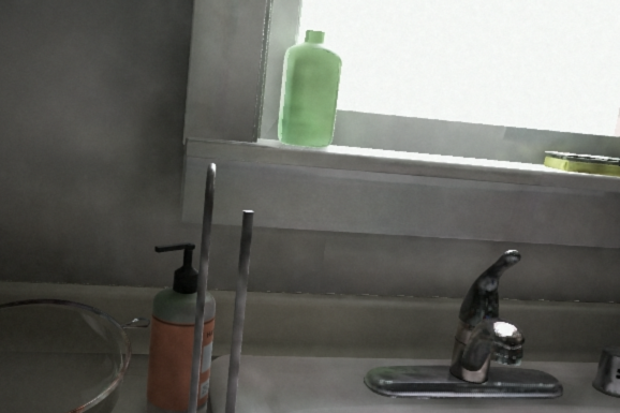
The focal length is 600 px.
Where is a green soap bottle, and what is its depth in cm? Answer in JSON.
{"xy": [308, 79], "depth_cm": 74.4}
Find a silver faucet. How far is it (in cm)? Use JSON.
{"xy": [393, 380], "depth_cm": 69.9}
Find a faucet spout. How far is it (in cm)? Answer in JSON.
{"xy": [499, 345], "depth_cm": 48.1}
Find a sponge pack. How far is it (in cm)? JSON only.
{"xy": [601, 166], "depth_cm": 82.2}
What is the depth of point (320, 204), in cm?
77.4
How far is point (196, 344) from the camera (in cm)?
35.0
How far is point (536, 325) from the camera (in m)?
0.869
